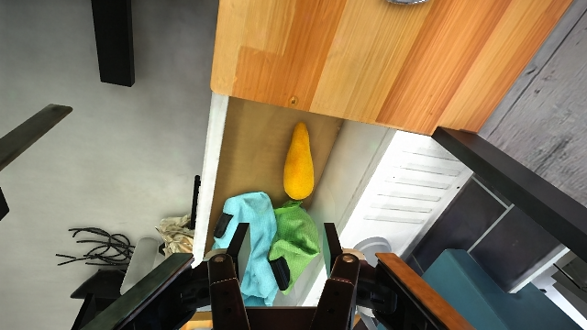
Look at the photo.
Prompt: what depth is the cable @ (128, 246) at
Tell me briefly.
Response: Roughly 102.4 cm from the viewpoint.

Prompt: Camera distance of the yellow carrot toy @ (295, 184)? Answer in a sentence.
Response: It's 33.7 cm away.

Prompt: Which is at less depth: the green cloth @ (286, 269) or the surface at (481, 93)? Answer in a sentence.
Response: The surface at (481, 93) is nearer.

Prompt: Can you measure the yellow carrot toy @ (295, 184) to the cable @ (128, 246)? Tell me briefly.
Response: Close to 97.2 cm.

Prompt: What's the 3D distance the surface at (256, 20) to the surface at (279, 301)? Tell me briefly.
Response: ~39.3 cm

